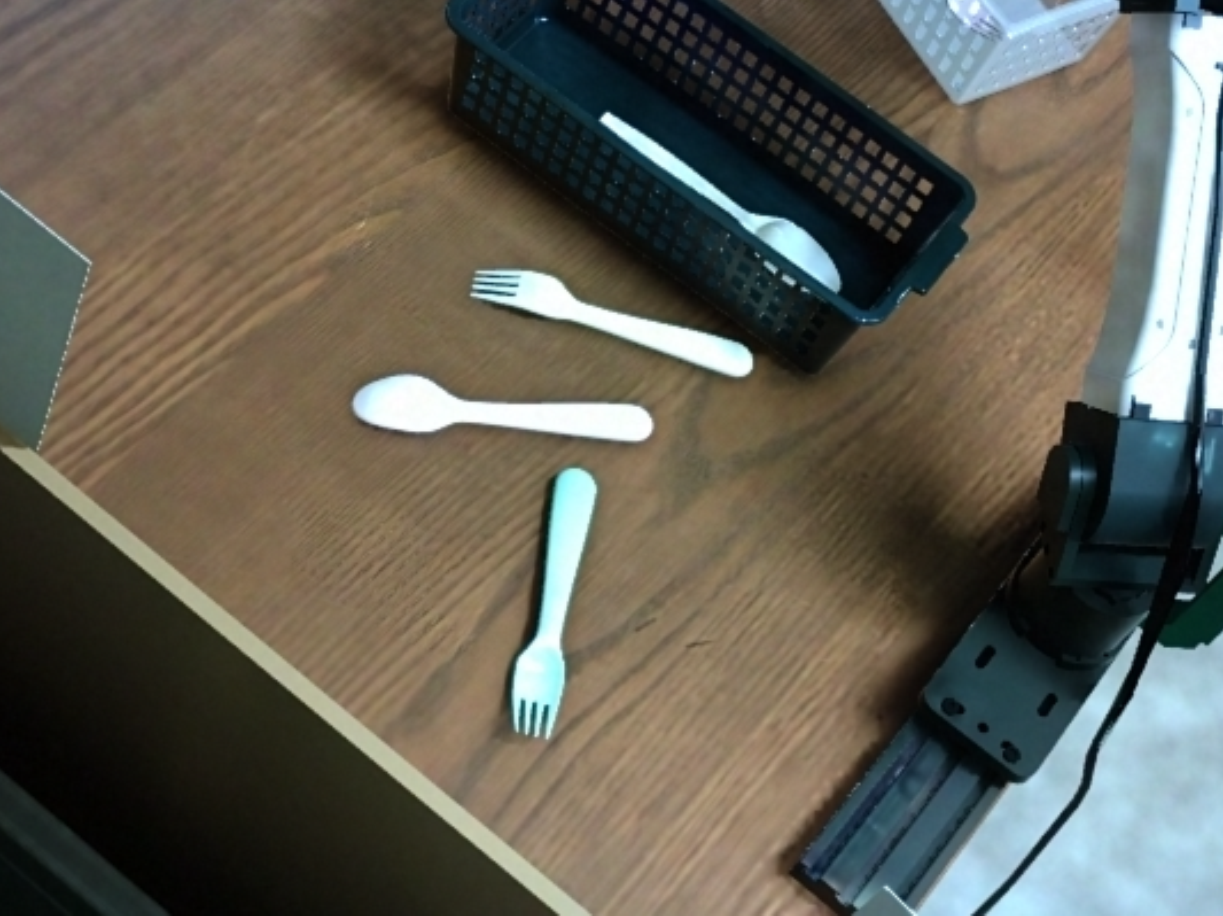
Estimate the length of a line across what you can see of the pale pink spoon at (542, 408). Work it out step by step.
True span ≈ 15.8 cm
Edges: (353, 400), (646, 413)
Span in the image = √((646 - 353)² + (413 - 400)²) = 293 px
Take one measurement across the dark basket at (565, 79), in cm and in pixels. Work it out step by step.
True span ≈ 14.0 cm
Edges: (622, 239), (769, 36)
Span in the image = √((769 - 622)² + (239 - 36)²) = 251 px
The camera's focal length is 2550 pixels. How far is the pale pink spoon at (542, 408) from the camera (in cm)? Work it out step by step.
Distance from the camera = focal length × true span / span in the image = 2550 × 15.8 / 293 = 137.5 cm
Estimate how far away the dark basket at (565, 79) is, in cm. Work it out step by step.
Distance from the camera = focal length × true span / span in the image = 2550 × 14.0 / 251 = 142.2 cm
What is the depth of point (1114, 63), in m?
1.608
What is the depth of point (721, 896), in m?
1.253
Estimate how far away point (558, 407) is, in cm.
135.8
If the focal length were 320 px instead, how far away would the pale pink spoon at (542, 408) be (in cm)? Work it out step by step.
Distance from the camera = focal length × true span / span in the image = 320 × 15.8 / 293 = 17.3 cm
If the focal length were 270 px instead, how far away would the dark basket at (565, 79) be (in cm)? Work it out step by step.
Distance from the camera = focal length × true span / span in the image = 270 × 14.0 / 251 = 15.1 cm
